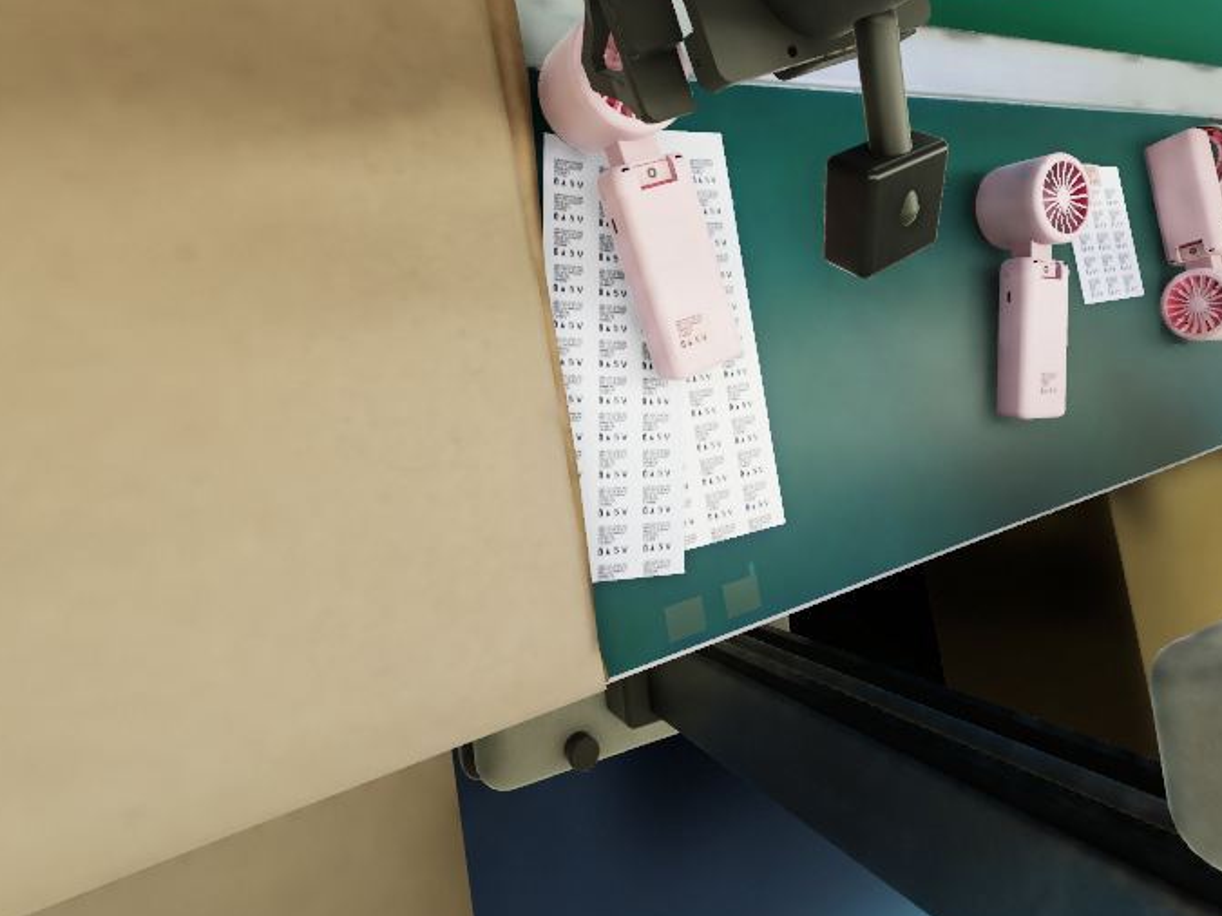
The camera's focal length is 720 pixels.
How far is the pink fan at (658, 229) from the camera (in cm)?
33.5
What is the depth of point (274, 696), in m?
0.263
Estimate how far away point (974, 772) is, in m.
0.448
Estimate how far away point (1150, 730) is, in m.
0.787
